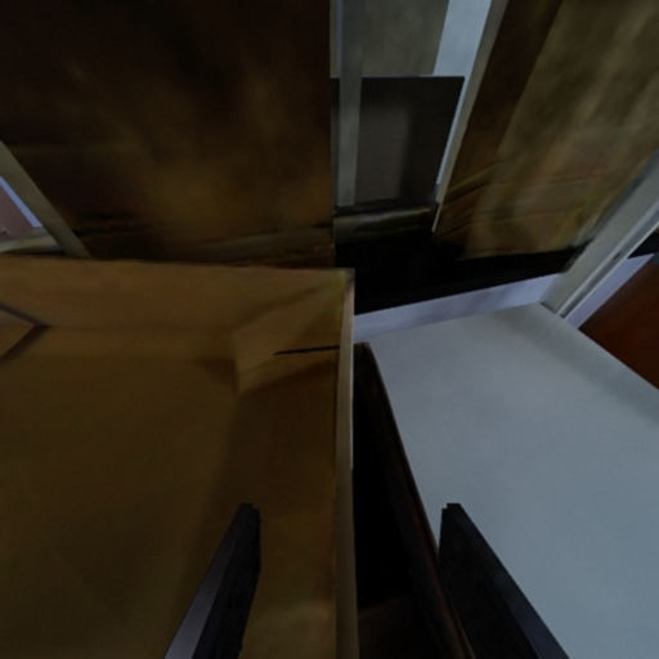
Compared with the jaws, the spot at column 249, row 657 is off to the left.
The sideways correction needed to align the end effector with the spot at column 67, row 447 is 16.1 centimetres left.
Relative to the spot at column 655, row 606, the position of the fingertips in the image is higher.
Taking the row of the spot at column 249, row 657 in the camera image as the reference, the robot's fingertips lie above it.
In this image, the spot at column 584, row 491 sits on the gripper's right.
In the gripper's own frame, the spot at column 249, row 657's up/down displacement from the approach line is 7.5 centimetres down.
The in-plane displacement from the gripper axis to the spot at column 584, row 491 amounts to 23.5 centimetres right and 10.2 centimetres down.
